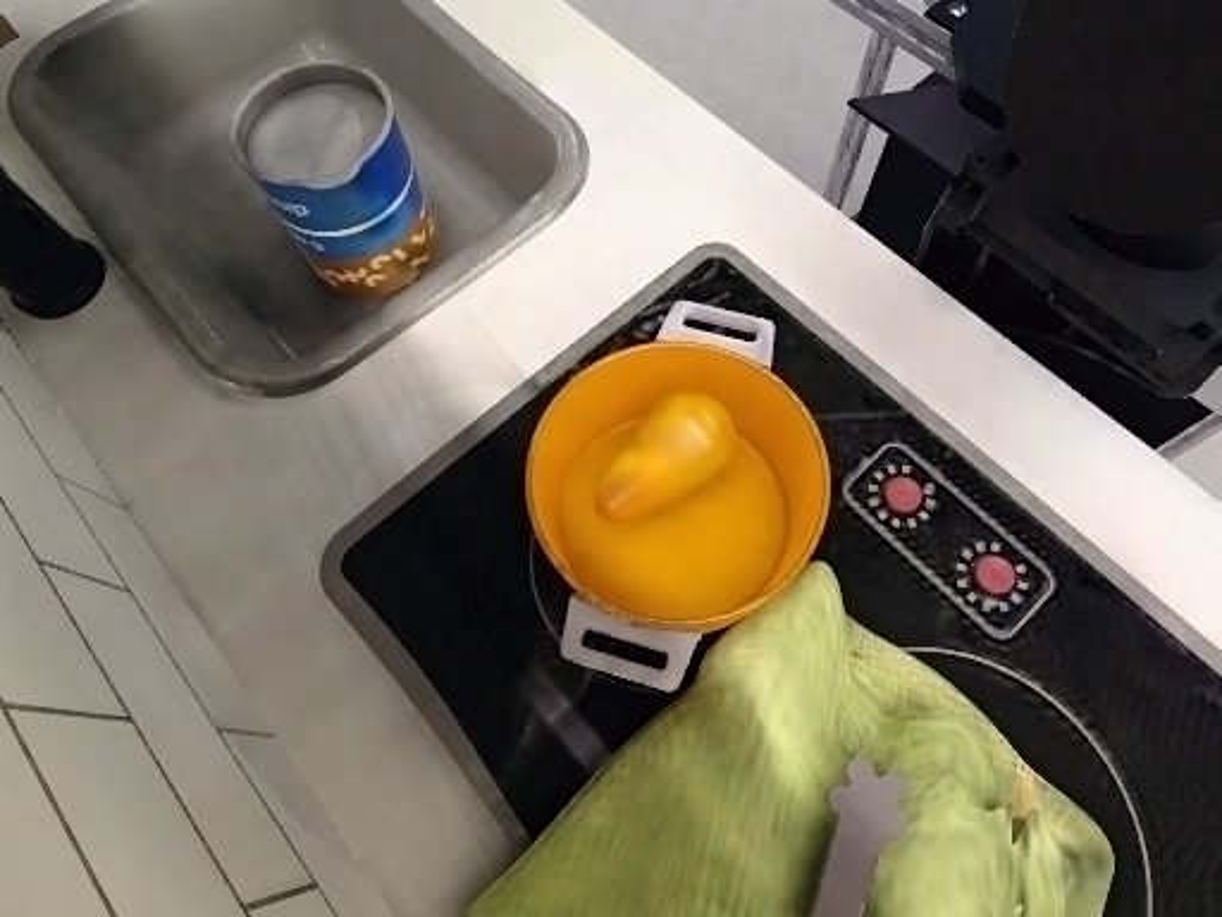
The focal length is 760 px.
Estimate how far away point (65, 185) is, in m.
0.321
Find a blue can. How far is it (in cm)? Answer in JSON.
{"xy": [366, 239], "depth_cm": 33.2}
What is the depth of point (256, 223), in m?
0.390
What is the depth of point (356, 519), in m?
0.260
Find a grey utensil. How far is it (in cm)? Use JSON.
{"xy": [853, 870], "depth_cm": 19.5}
